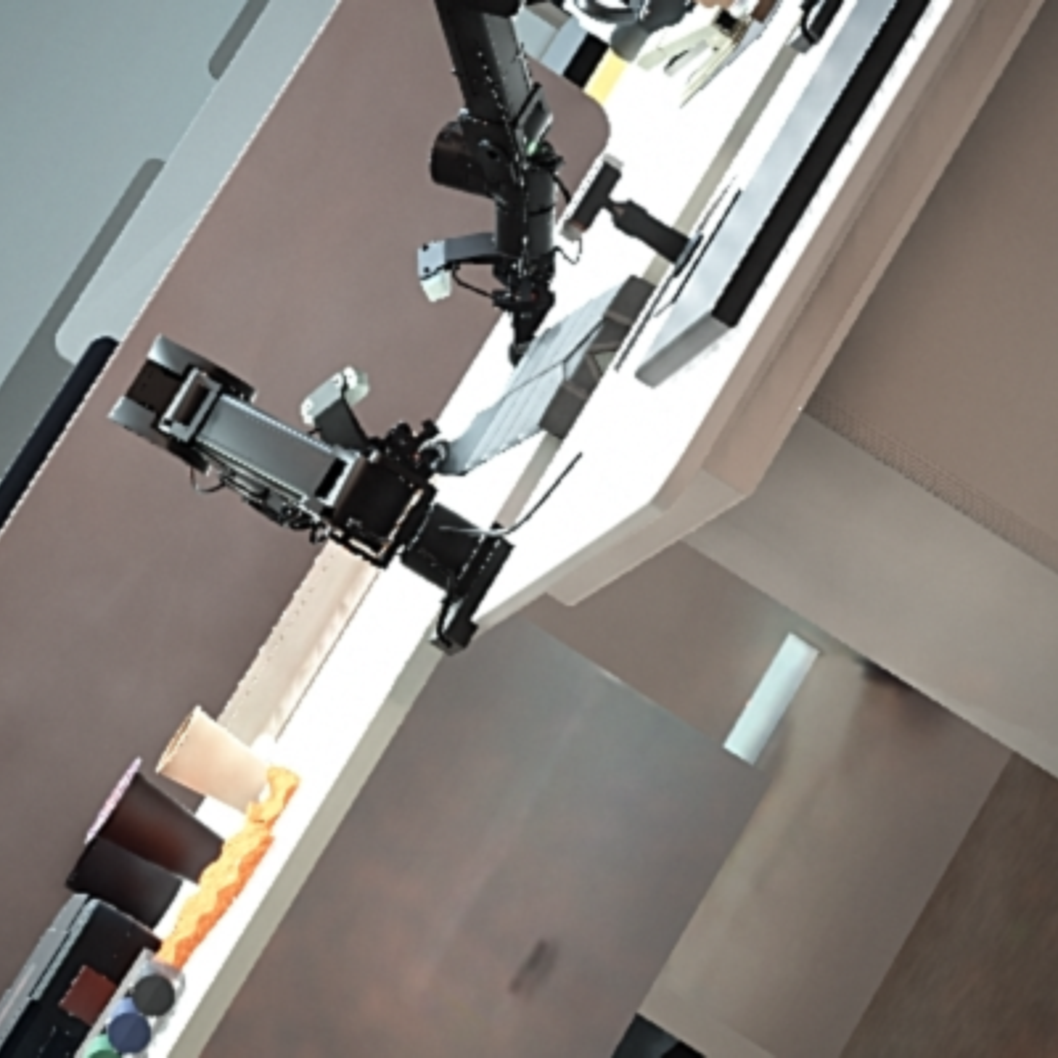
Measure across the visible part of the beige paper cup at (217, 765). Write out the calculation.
Actual span ≈ 6.2 cm
Opposite edges: (199, 793), (236, 738)
Apparent span = sqrt((236 - 199)^2 + (793 - 738)^2) = 66 px
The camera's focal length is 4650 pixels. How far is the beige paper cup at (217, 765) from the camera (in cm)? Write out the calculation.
Depth = focal length * actual span / apparent span = 4650 * 6.2 / 66 = 436.8 cm
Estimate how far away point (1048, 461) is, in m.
3.233
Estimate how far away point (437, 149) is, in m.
4.376
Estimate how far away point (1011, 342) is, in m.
3.241
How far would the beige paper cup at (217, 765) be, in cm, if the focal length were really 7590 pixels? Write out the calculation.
Depth = focal length * actual span / apparent span = 7590 * 6.2 / 66 = 713.0 cm
